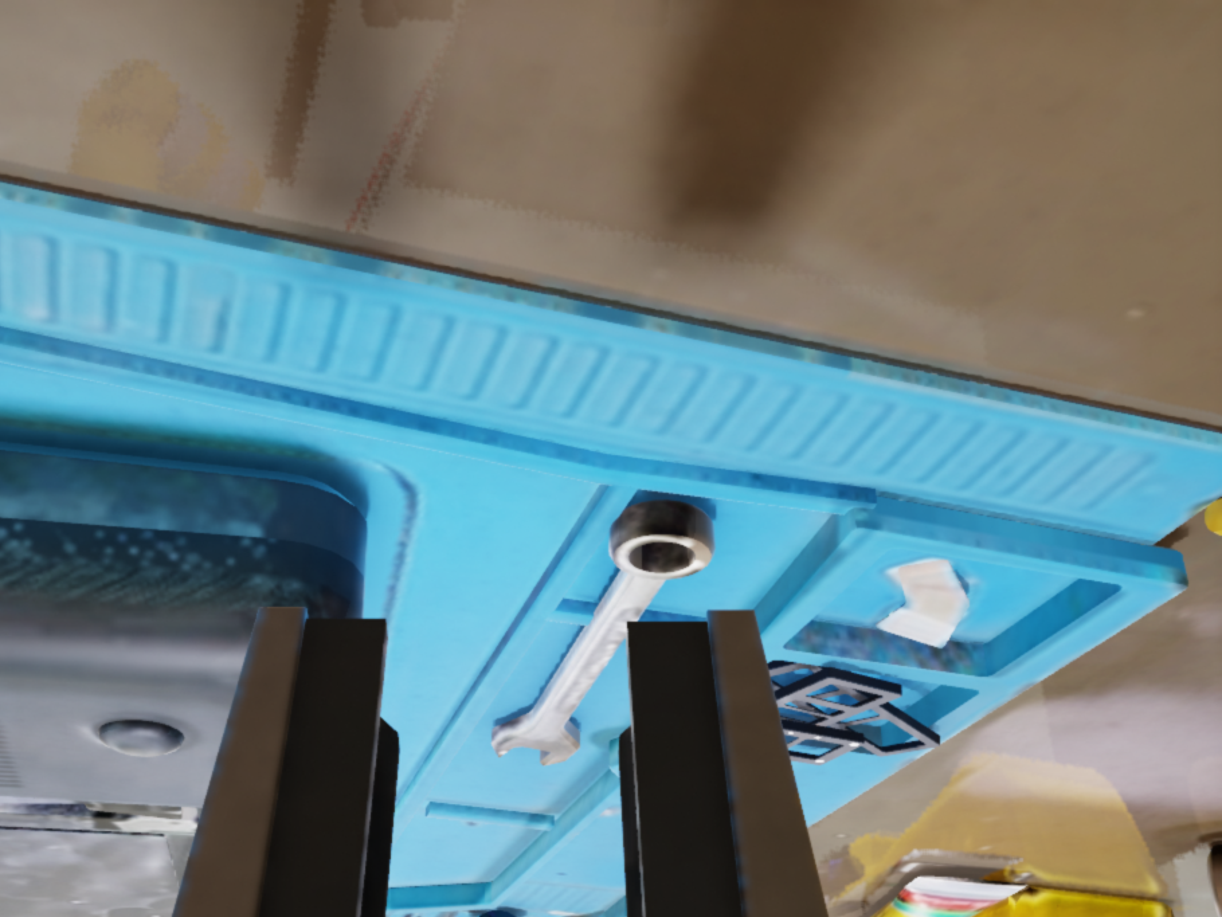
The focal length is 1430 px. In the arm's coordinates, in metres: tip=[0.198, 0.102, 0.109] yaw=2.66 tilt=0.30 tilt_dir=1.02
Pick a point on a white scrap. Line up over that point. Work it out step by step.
White scrap: pixel (948, 603)
Spot straight below the gripper: (521, 279)
Offset right in the picture ≈ 0.067 m
Offset up in the picture ≈ -0.071 m
Picture right, in the arm's axes = (cos(yaw), sin(yaw)) = (cos(2.66), sin(2.66)) = (-0.886, 0.463)
Picture up, in the arm's axes = (-sin(yaw), cos(yaw)) = (-0.463, -0.886)
Move = offset right · picture right + offset up · picture up = 0.067 · (-0.886, 0.463) + (-0.071) · (-0.463, -0.886) = (-0.026, 0.094) m
New position = tip + move = (0.198, 0.102) + (-0.026, 0.094) = (0.172, 0.196) m
Length of the move = √((-0.026)² + 0.094²) = 0.098 m
Lined up before moving (within 0.02 m)? 0.098 ≥ 0.02, so no
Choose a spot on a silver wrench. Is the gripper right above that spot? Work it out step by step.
Silver wrench: pixel (650, 539)
Spot straight below the gripper: (521, 279)
Offset right in the picture ≈ 0.019 m
Offset up in the picture ≈ -0.044 m
Picture right, in the arm's axes = (cos(yaw), sin(yaw)) = (cos(2.66), sin(2.66)) = (-0.886, 0.463)
Picture up, in the arm's axes = (-sin(yaw), cos(yaw)) = (-0.463, -0.886)
Move = offset right · picture right + offset up · picture up = 0.019 · (-0.886, 0.463) + (-0.044) · (-0.463, -0.886) = (0.004, 0.048) m
New position = tip + move = (0.198, 0.102) + (0.004, 0.048) = (0.202, 0.150) m
Length of the move = √(0.004² + 0.048²) = 0.048 m
Lined up (within 0.02 m)? 0.048 ≥ 0.02, so no
